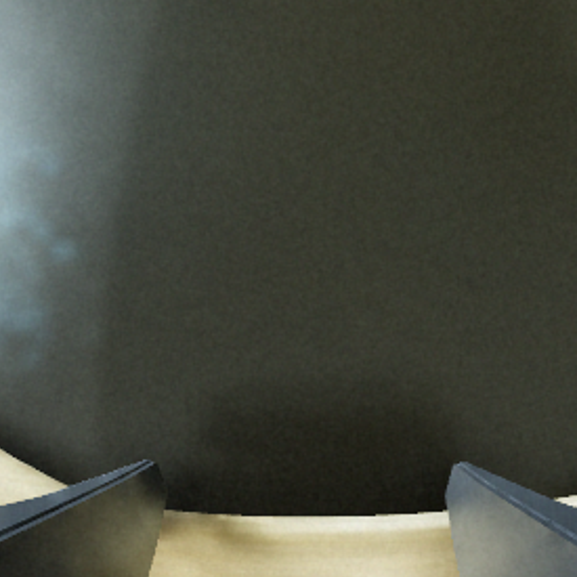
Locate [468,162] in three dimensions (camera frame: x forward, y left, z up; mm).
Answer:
(133, -45, 31)

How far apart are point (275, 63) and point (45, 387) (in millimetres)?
102

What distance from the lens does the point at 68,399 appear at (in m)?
0.13

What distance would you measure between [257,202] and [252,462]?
0.06 meters

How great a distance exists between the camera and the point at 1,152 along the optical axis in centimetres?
14.5

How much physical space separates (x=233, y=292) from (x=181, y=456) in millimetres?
40

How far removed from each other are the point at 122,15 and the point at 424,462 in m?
0.15

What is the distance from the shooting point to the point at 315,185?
13.5cm

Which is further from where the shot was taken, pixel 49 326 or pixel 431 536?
pixel 49 326

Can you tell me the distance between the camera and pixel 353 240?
13.2 cm

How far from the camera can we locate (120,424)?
12.7 cm

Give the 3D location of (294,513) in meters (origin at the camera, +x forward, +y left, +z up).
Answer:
(0.121, -0.001, -0.050)

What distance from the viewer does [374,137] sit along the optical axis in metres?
0.14

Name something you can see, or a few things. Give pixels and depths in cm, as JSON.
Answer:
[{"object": "wooden salad fork", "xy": [286, 563], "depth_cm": 10.8}]

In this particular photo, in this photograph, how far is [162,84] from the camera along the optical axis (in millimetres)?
144

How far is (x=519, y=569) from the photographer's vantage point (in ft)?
0.22

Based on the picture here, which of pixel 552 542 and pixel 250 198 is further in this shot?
pixel 250 198

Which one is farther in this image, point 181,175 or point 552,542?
point 181,175
